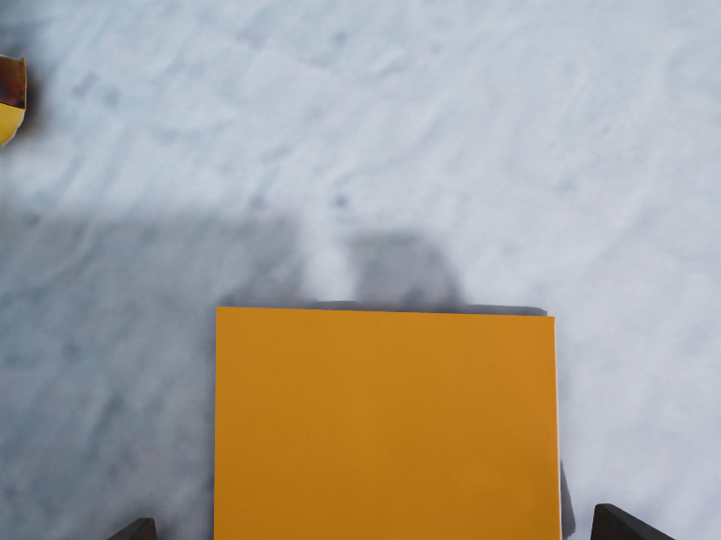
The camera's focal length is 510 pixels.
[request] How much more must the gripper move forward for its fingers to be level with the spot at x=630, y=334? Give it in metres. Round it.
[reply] Around 0.02 m to go.
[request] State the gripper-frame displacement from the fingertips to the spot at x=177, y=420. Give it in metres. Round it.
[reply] It's 0.04 m left, 0.02 m up and 0.02 m forward.
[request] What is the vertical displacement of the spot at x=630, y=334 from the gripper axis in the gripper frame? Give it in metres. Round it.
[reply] The spot at x=630, y=334 is 0.04 m up.
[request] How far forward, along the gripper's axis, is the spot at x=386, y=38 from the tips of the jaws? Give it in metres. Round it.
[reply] About 0.05 m along the axis.
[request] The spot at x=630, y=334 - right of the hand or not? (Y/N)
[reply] Y
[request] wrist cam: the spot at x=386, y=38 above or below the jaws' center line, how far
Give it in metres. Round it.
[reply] Just 0.10 m up.
